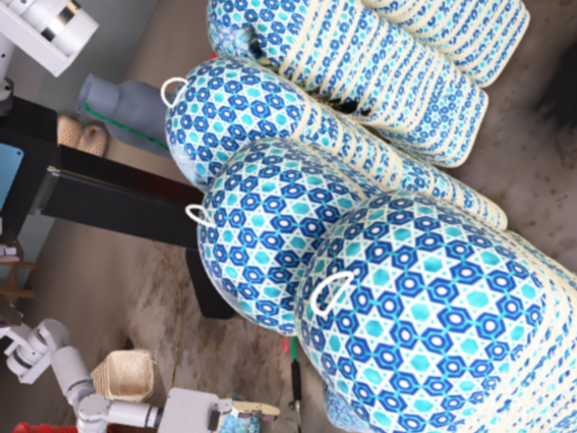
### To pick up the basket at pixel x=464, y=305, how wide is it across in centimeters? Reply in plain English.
The real-world width of the basket at pixel x=464, y=305 is close to 20.3cm.

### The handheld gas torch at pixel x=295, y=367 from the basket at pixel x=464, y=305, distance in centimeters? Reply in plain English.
Measured in 3D, the distance from the handheld gas torch at pixel x=295, y=367 to the basket at pixel x=464, y=305 is 118.6cm.

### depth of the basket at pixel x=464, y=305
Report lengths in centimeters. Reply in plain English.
In this image, the depth of the basket at pixel x=464, y=305 is roughly 36.9cm.

